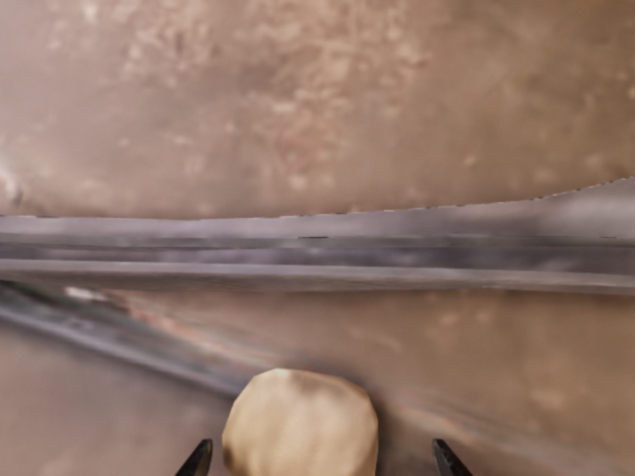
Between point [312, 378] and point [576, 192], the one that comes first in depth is point [576, 192].
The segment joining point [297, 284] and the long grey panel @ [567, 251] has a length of 8.8 cm.
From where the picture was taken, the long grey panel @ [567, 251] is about 12.2 cm away.
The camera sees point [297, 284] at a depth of 13.1 cm.
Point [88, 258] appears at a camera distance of 14.4 cm.
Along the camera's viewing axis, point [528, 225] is 11.8 cm out.
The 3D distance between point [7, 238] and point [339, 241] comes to 10.9 cm.
